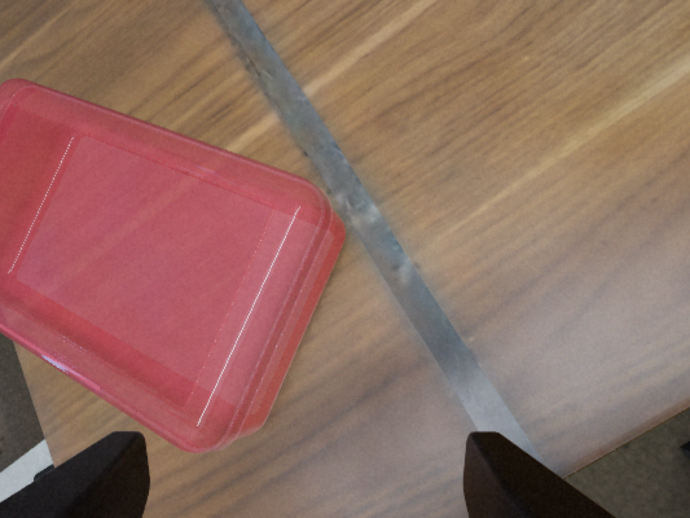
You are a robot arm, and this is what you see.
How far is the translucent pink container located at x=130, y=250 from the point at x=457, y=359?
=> Looks like 0.15 metres.
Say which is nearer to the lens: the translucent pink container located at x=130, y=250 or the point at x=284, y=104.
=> The translucent pink container located at x=130, y=250 is closer to the camera.
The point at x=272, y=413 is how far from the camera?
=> About 0.25 metres from the camera.
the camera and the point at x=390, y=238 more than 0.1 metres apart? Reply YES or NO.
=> YES
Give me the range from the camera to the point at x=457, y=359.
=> Approximately 0.23 metres.
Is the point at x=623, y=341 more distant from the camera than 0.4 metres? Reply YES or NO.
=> NO
